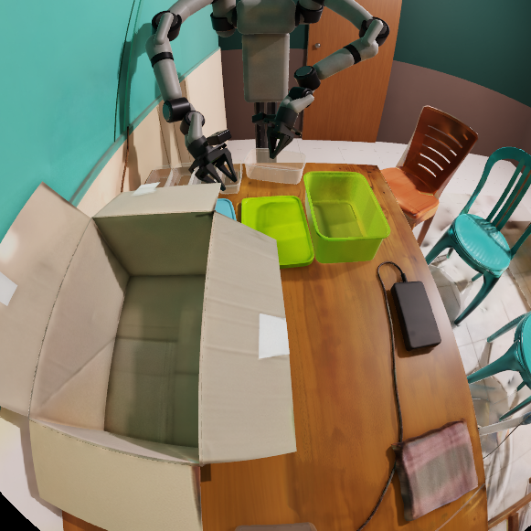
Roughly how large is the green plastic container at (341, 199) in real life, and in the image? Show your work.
Real size: about 17.8 cm
Opposite edges: (307, 218), (383, 213)
Apparent size = sqrt((383 - 307)^2 + (218 - 213)^2) = 76 px
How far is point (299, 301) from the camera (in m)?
0.511
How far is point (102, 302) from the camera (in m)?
0.408
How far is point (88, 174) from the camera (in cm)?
48.5
